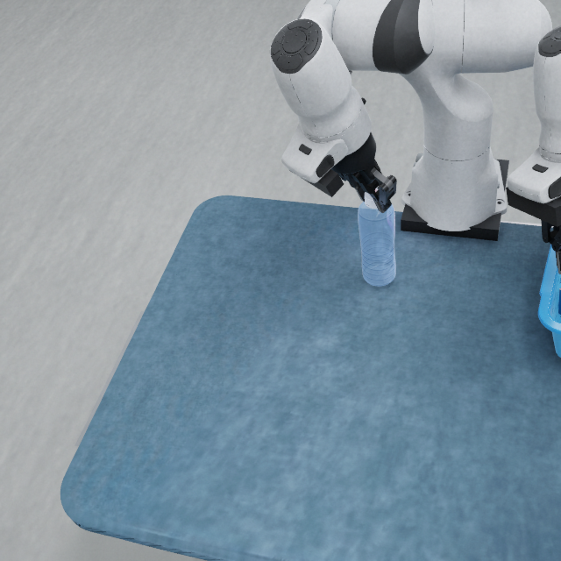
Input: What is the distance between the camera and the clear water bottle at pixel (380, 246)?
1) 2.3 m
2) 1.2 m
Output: 2
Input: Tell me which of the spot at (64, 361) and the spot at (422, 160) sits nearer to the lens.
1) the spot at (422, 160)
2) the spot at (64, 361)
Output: 1
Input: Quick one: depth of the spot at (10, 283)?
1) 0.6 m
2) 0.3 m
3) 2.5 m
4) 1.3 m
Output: 3
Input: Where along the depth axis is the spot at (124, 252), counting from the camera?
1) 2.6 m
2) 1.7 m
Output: 1
